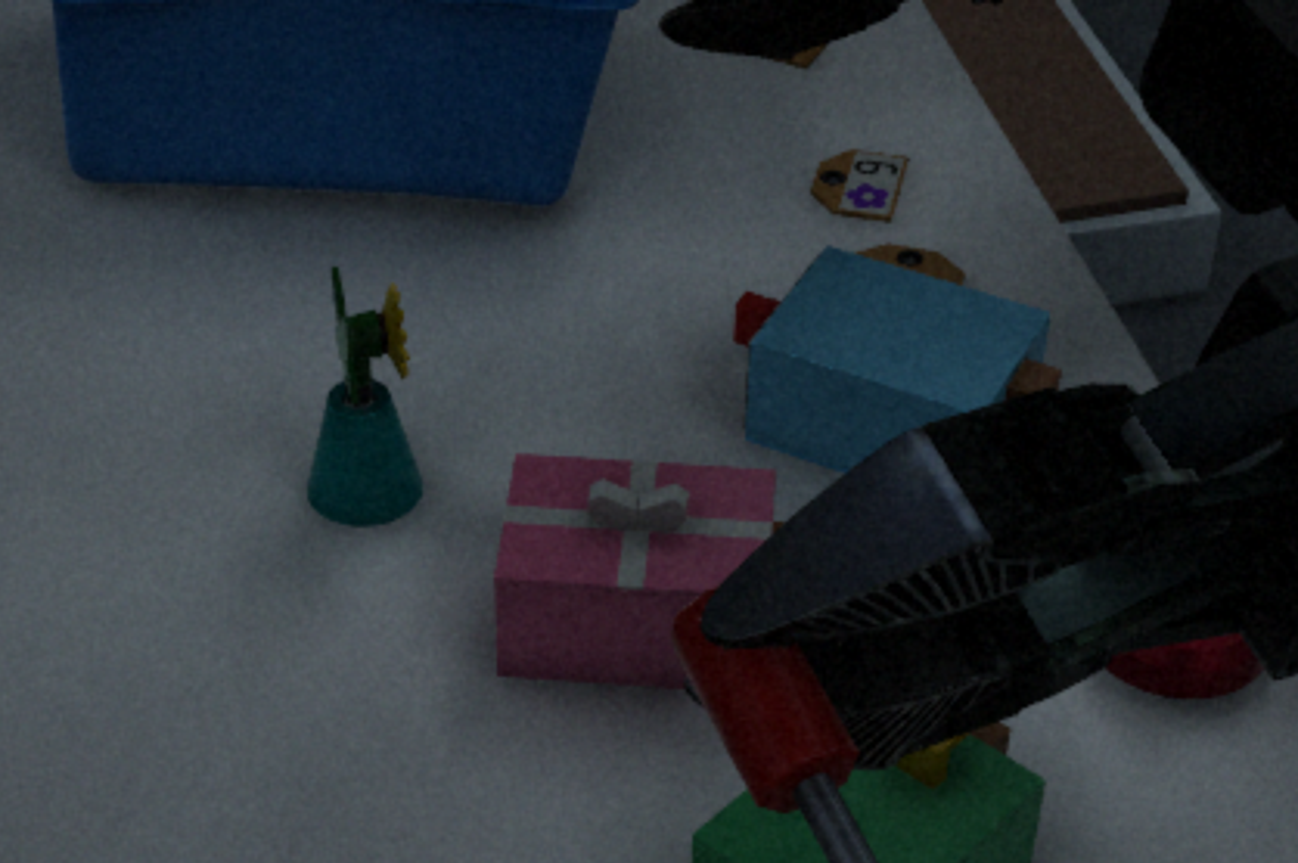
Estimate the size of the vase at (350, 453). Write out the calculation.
True span ≈ 4.1 cm
Endpoints: (314, 453), (413, 453)
Span in pixels = 413 - 314 = 99 px
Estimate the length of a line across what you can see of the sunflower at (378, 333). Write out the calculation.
True span ≈ 2.8 cm
Endpoints: (335, 339), (403, 330)
Span in pixels = sqrt((403 - 335)^2 + (339 - 330)^2) = 69 px
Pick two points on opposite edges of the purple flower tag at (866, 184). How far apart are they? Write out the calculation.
True span ≈ 4.2 cm
Endpoints: (814, 177), (900, 190)
Span in pixels = sqrt((900 - 814)^2 + (190 - 177)^2) = 87 px
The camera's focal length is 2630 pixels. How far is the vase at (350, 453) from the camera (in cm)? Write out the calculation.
Distance = focal length * true span / span in pixels = 2630 * 4.1 / 99 = 108.9 cm
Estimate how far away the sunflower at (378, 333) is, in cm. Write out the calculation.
Distance = focal length * true span / span in pixels = 2630 * 2.8 / 69 = 106.7 cm
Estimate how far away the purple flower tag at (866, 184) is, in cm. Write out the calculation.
Distance = focal length * true span / span in pixels = 2630 * 4.2 / 87 = 127.0 cm
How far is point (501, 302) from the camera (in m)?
1.216
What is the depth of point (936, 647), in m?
0.531
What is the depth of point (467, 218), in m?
1.265
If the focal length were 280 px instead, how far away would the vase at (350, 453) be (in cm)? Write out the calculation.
Distance = focal length * true span / span in pixels = 280 * 4.1 / 99 = 11.6 cm
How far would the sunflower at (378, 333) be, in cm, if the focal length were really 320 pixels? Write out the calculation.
Distance = focal length * true span / span in pixels = 320 * 2.8 / 69 = 13.0 cm
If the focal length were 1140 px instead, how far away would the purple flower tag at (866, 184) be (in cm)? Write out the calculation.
Distance = focal length * true span / span in pixels = 1140 * 4.2 / 87 = 55.0 cm
